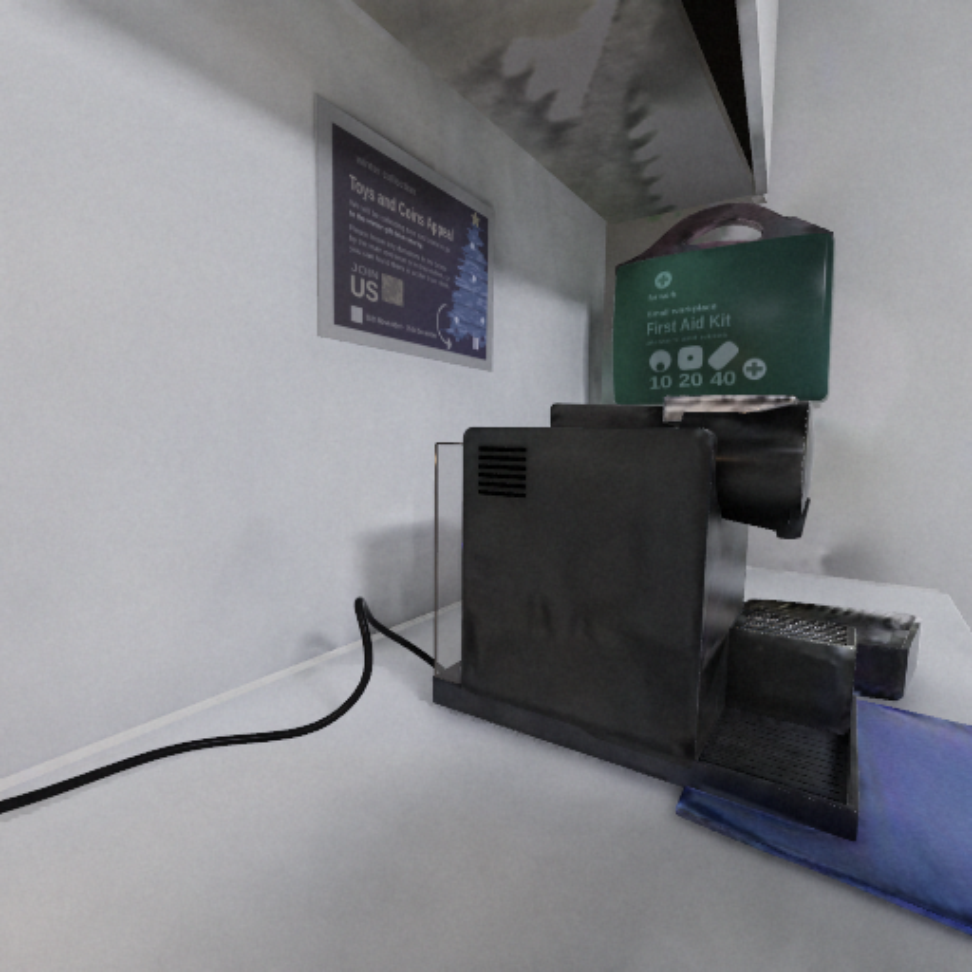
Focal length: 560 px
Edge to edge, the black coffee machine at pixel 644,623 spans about 12.1 inches.
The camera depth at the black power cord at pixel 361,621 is 17.1 inches.
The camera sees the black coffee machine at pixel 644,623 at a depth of 14.6 inches.
